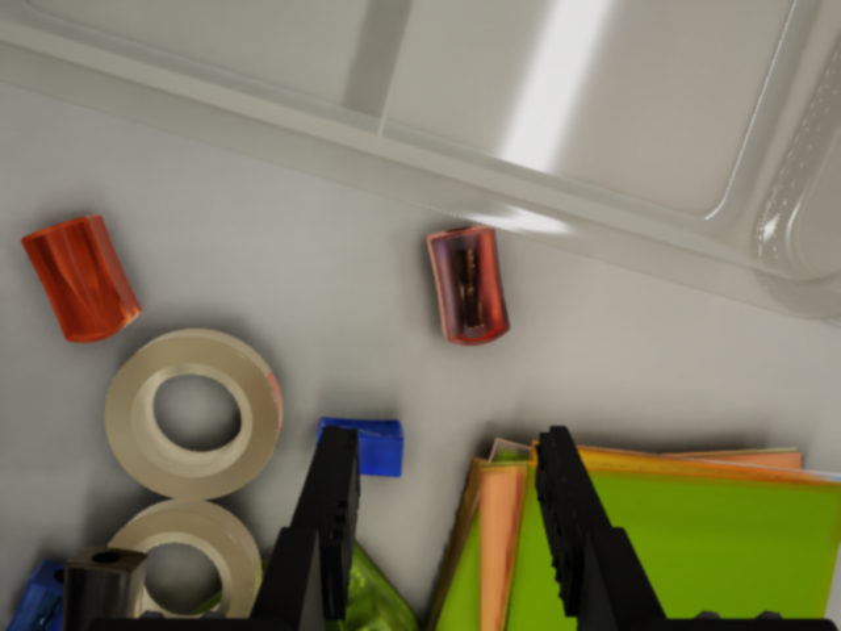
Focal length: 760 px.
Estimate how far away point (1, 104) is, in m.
0.211
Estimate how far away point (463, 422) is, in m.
0.241
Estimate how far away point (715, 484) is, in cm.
22.7
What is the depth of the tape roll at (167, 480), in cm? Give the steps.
Real span ≈ 5.1 cm
Edge pixels: (132, 477), (257, 352)
Span in the image = √((257 - 132)² + (477 - 352)²) = 177 px
Depth = focal length · real span / span in the image = 760 · 5.1 / 177 = 21.9 cm
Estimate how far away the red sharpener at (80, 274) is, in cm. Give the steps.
Real span ≈ 3.4 cm
Edge pixels: (59, 223), (107, 337)
Span in the image = √((107 - 59)² + (337 - 223)²) = 124 px
Depth = focal length · real span / span in the image = 760 · 3.4 / 124 = 20.8 cm
